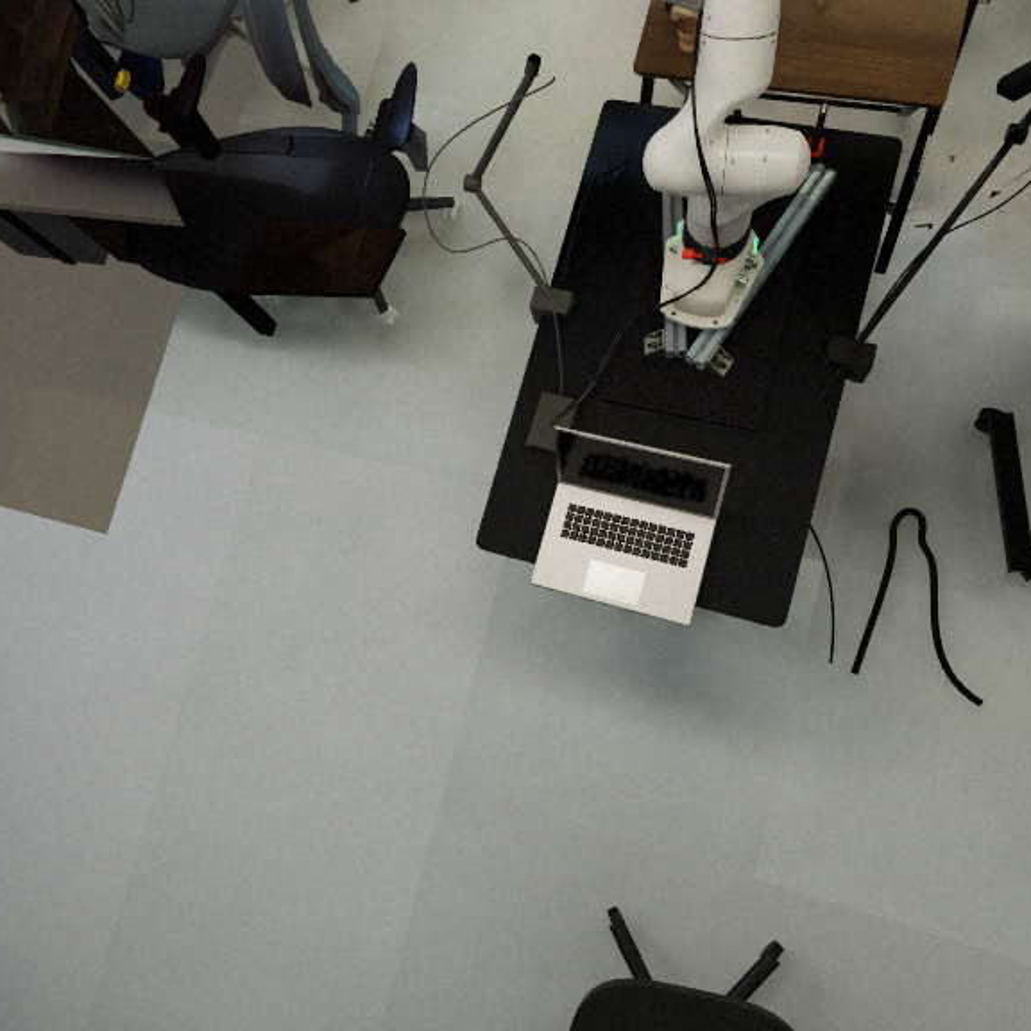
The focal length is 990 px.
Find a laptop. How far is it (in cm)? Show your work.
Position in the image: (643, 553)
Endpoints: (550, 510), (710, 545)
Size in the image = sqrt((710 - 550)**2 + (545 - 510)**2) = 164 px
Real size ~ 30.9 cm
Distance from the camera = focal length * real size / size in the image = 990 * 30.9 / 164 = 186.5 cm
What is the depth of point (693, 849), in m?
2.450
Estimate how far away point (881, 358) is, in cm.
257.4
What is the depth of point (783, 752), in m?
2.446
